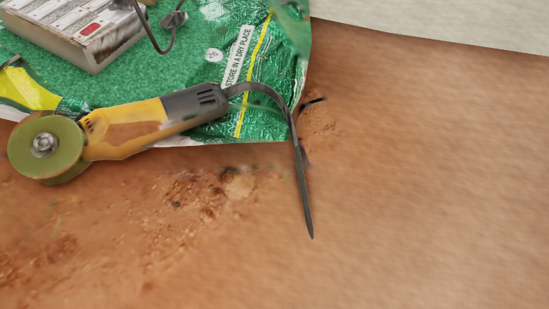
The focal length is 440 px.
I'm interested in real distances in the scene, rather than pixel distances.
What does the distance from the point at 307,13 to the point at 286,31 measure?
6.7 cm

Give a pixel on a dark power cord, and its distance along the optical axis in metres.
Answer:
(277, 97), 0.682 metres

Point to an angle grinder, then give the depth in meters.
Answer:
[127,129], 0.615 meters

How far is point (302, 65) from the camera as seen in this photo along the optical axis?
0.766m

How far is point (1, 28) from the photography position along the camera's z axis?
74.5cm

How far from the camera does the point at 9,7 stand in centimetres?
70.8

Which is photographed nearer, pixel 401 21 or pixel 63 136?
pixel 63 136

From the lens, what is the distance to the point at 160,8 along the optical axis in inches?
32.78

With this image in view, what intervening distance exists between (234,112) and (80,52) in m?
0.249

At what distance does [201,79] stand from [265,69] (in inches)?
4.39

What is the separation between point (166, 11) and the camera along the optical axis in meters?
0.828

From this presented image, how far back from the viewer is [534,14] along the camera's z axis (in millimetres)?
802

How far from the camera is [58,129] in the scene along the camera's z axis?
0.596m

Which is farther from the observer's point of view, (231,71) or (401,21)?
(401,21)

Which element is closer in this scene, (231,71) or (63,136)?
(63,136)

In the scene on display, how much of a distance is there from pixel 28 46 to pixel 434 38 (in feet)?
2.280

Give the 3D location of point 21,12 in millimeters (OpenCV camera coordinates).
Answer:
(-402, -226, 703)

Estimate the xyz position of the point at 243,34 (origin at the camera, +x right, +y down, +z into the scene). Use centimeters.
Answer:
(-5.7, -21.8, 80.5)

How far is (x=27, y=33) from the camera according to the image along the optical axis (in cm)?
71.9
